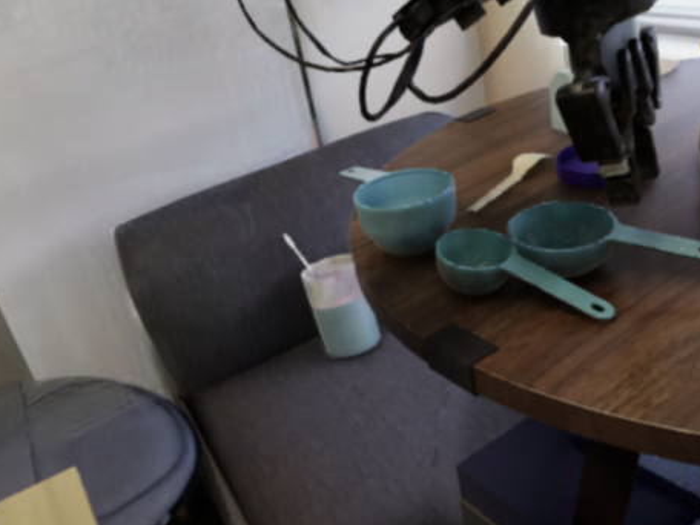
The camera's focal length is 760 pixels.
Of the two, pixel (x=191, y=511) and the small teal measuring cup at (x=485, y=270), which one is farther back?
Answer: pixel (x=191, y=511)
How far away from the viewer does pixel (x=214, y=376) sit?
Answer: roughly 5.7 ft
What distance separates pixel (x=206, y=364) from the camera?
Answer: roughly 5.7 ft
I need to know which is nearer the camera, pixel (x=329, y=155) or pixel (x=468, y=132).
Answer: pixel (x=468, y=132)
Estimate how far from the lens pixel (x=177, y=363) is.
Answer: roughly 5.5 ft
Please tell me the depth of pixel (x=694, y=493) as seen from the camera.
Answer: roughly 3.0 ft
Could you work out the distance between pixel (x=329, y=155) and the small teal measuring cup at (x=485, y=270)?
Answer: roughly 4.5 ft
